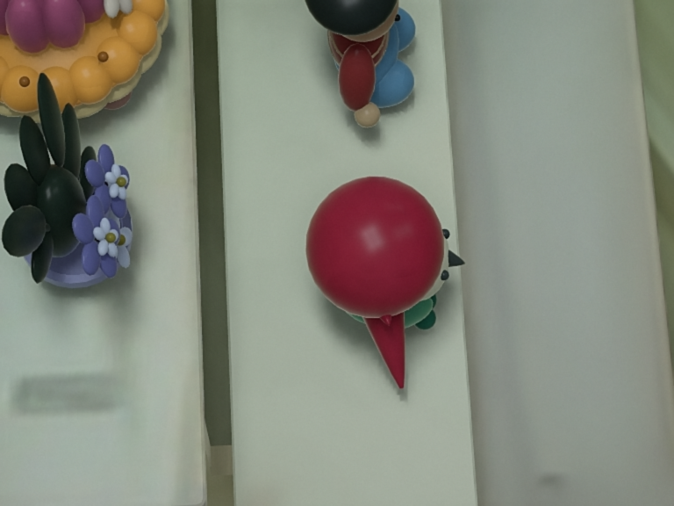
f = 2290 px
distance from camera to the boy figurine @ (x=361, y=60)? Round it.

Approximately 60 centimetres

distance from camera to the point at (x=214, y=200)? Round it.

Approximately 73 centimetres

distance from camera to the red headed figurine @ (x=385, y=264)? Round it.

Approximately 56 centimetres

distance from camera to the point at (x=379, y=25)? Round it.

Approximately 58 centimetres

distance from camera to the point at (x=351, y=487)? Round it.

Approximately 59 centimetres

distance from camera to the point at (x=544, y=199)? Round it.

Approximately 68 centimetres

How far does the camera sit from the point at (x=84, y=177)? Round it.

Approximately 53 centimetres

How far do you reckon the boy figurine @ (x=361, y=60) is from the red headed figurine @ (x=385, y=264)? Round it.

Approximately 7 centimetres

